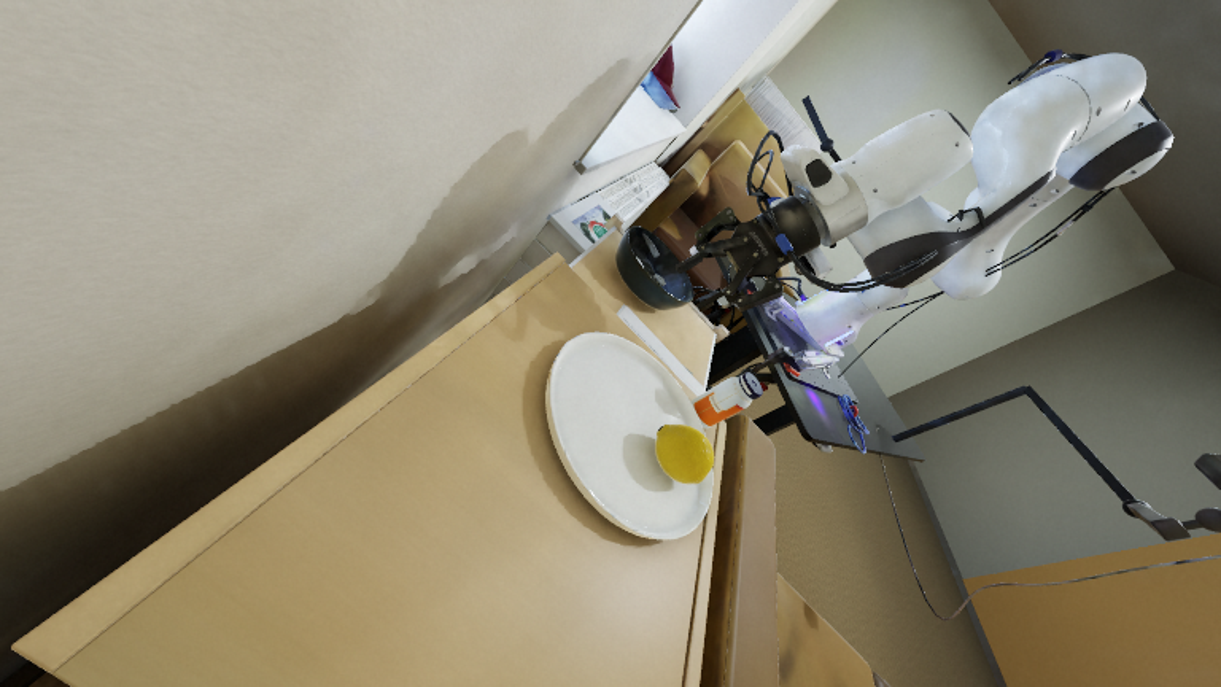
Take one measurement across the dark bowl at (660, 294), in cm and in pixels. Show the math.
Actual size ≈ 17.2 cm
Edge pixels: (620, 240), (685, 305)
Size in the image = sqrt((685 - 620)^2 + (305 - 240)^2) = 92 px
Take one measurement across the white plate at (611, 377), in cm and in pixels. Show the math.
Actual size ≈ 26.0 cm
Edge pixels: (578, 335), (678, 537)
Size in the image = sqrt((678 - 578)^2 + (537 - 335)^2) = 225 px
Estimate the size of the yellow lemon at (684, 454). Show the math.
Actual size ≈ 6.5 cm
Edge pixels: (684, 425), (684, 483)
Size in the image = 483 - 425 = 58 px
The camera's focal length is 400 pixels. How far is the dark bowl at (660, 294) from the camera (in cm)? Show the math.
Depth = focal length * actual size / size in the image = 400 * 17.2 / 92 = 74.8 cm
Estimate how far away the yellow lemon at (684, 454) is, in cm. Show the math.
Depth = focal length * actual size / size in the image = 400 * 6.5 / 58 = 44.8 cm
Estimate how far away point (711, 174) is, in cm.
213.9
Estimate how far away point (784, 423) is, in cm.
179.3
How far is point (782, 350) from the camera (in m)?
0.941
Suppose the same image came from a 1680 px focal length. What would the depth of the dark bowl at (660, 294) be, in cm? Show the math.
Depth = focal length * actual size / size in the image = 1680 * 17.2 / 92 = 314.1 cm
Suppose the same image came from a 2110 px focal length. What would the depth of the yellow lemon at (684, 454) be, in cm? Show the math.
Depth = focal length * actual size / size in the image = 2110 * 6.5 / 58 = 236.5 cm
